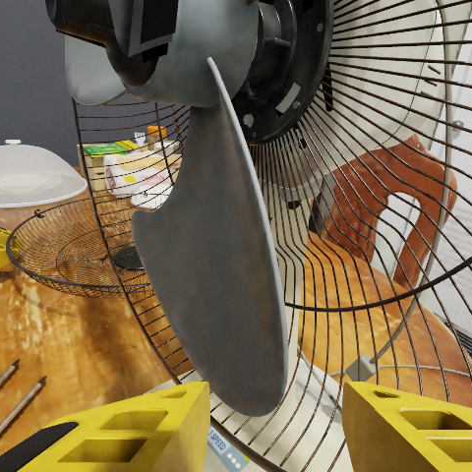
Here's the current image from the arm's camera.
Distance-wise, which is closer to the fingertips: the spot at pixel (311, 40) or the spot at pixel (219, 38)?
1. the spot at pixel (311, 40)
2. the spot at pixel (219, 38)
2
What is the separation between the fingertips and the spot at pixel (109, 24)?
1. 86 millimetres
2. 250 millimetres
3. 147 millimetres
3
